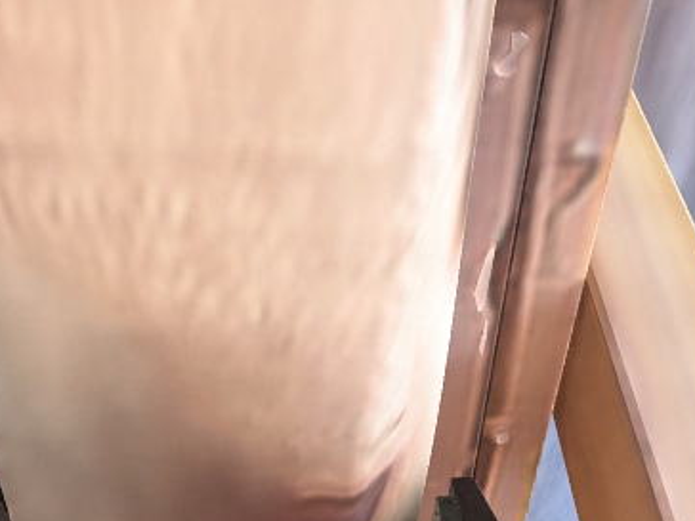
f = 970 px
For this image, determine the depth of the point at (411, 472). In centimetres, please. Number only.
10.3
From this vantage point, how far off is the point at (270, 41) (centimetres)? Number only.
5.9
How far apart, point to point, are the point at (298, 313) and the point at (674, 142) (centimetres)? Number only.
81.2
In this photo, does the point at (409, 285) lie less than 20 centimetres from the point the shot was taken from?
yep
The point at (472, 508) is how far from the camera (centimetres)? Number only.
10.8
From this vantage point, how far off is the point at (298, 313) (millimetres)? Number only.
75
